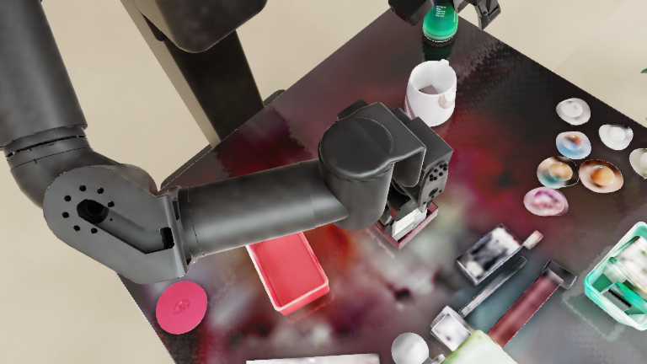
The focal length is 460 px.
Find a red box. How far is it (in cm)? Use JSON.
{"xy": [281, 262], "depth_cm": 81.1}
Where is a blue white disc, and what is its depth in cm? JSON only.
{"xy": [573, 142], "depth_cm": 85.1}
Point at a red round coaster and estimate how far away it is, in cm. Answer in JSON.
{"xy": [189, 306], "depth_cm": 79.3}
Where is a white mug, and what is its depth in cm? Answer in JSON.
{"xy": [427, 71], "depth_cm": 89.6}
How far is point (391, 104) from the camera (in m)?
0.944
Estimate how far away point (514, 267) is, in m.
0.749
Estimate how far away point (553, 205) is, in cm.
80.0
